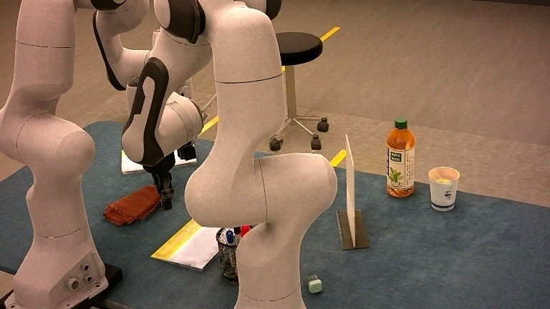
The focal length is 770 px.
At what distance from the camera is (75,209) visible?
1.562 m

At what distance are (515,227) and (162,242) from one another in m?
0.819

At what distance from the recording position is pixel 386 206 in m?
1.887

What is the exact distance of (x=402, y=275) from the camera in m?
1.645

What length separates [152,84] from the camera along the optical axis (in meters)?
1.433

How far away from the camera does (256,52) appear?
1189mm

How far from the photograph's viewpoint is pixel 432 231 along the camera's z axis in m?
1.780

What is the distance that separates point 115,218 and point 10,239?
25.4 centimetres

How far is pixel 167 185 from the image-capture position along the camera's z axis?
1.724 metres

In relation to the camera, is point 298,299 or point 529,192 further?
point 529,192

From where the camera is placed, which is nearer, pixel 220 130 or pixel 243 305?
pixel 220 130

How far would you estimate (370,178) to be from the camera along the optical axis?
2010 millimetres

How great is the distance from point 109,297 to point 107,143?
74.4cm

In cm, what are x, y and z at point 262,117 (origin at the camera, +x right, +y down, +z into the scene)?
(-2.0, -5.8, 121.2)

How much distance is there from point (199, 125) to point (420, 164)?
83.64 inches

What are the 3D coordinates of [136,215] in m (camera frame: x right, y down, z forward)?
(-0.341, 0.151, 1.898)

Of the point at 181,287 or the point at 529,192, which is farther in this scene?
the point at 529,192

